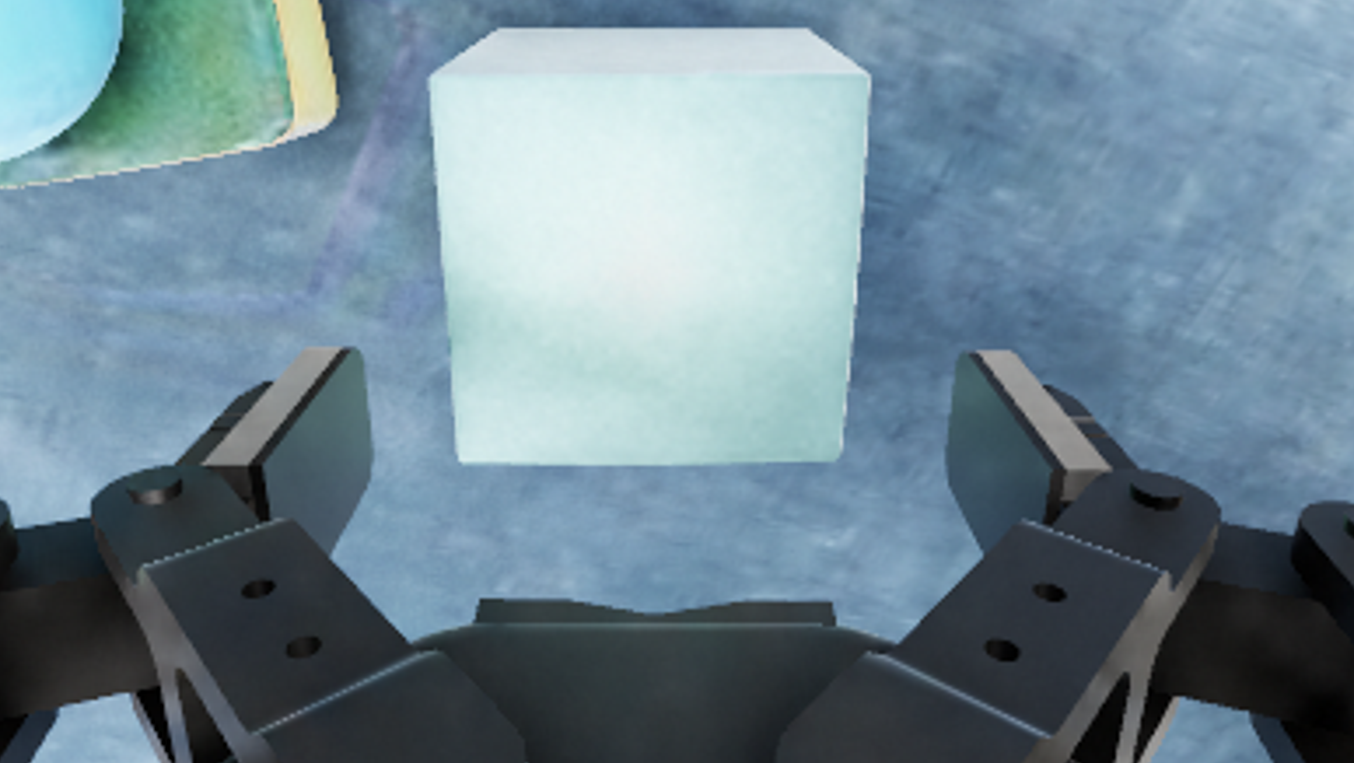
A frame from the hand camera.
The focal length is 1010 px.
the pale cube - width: 71 mm.
